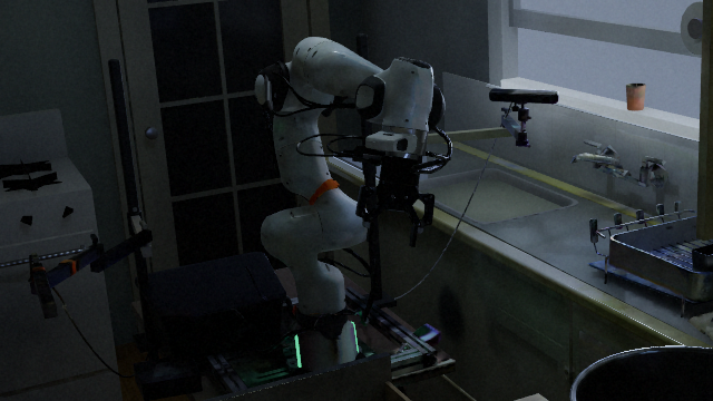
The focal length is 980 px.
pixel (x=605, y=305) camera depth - 225 cm
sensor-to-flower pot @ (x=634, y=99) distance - 283 cm
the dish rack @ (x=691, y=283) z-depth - 212 cm
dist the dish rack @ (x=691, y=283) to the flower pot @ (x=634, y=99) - 86 cm
